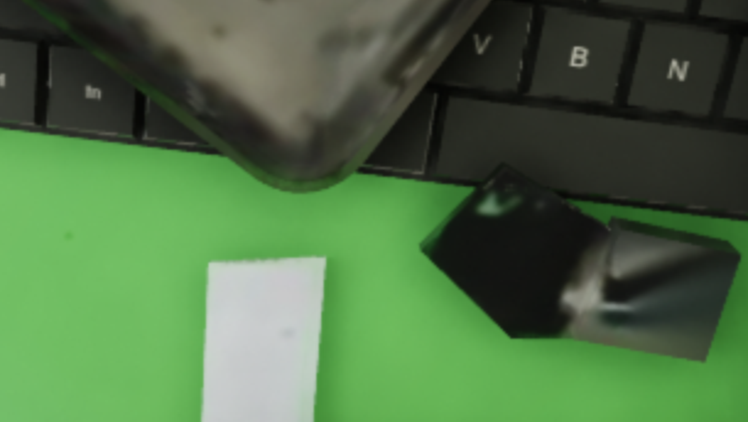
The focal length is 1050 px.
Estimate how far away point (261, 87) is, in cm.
17.7
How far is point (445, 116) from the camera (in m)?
0.19
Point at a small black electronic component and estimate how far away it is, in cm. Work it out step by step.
Pixel: (555, 263)
Edges: (438, 225), (718, 324)
Span in the image = √((718 − 438)² + (324 − 225)²) = 297 px
True span ≈ 5.6 cm
Depth = focal length × true span ÷ span in the image = 1050 × 5.6 ÷ 297 = 19.8 cm
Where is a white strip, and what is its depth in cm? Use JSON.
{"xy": [261, 315], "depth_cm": 20.2}
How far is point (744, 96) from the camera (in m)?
0.19
